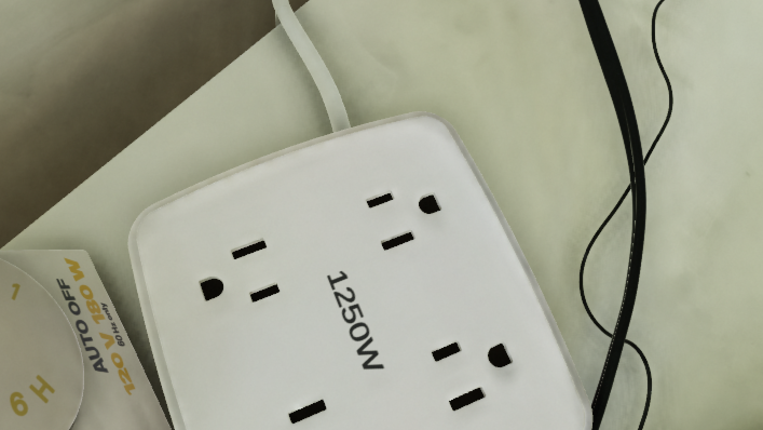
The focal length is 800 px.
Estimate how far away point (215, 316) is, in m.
0.20
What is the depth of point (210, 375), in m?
0.20
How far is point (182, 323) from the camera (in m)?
0.20
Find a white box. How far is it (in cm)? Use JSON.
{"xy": [267, 282], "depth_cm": 21.0}
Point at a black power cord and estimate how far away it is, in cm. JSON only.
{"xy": [639, 201], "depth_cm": 23.2}
